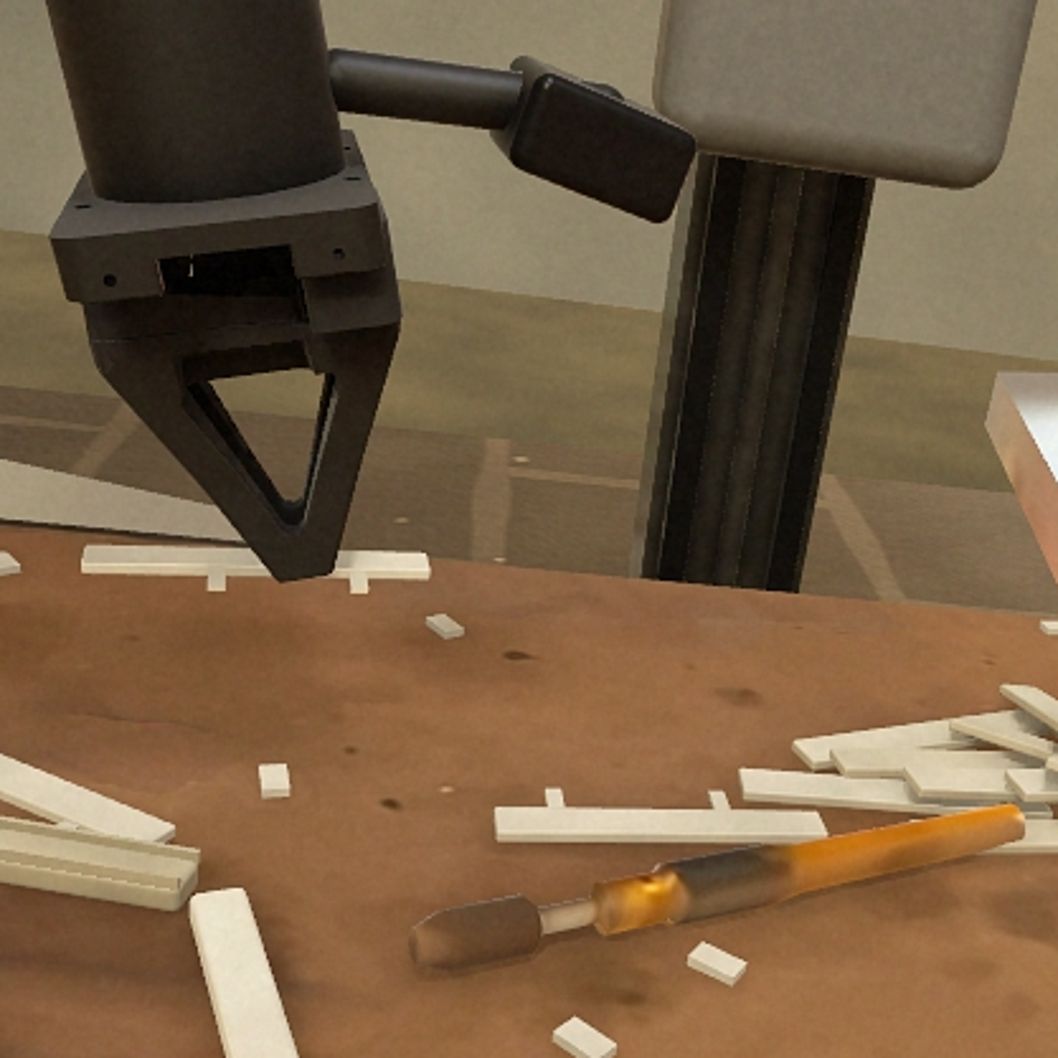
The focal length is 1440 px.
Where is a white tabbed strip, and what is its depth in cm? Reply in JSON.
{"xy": [734, 820], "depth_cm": 37.4}
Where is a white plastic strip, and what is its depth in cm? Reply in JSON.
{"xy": [120, 556], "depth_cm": 36.4}
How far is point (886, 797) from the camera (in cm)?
39.6
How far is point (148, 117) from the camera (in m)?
0.300
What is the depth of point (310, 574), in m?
0.374
